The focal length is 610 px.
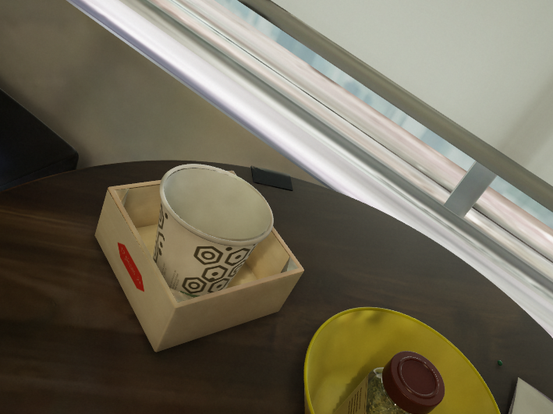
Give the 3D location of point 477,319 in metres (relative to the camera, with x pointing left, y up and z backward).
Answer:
(-0.225, -0.126, -0.678)

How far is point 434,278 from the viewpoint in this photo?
0.700 meters

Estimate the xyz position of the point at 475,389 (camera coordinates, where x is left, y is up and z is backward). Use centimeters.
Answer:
(-17.0, -15.6, -51.7)

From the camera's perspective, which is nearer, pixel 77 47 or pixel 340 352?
pixel 340 352

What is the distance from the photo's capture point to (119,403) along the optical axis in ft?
1.487

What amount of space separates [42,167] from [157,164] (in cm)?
64.2

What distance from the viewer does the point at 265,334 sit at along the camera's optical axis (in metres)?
0.550

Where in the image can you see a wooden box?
(253, 284)

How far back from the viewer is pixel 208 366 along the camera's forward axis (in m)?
0.504

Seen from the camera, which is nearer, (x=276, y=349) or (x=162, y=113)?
(x=276, y=349)

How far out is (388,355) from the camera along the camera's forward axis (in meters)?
0.547

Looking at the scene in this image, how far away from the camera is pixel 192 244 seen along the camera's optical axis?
17.71 inches

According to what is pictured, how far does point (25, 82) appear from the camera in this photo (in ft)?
4.723

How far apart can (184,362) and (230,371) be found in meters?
0.040

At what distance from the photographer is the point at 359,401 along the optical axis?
45.6cm

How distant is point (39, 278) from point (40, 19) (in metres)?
0.997

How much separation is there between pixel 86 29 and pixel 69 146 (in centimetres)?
24.9

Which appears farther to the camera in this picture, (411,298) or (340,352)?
(411,298)
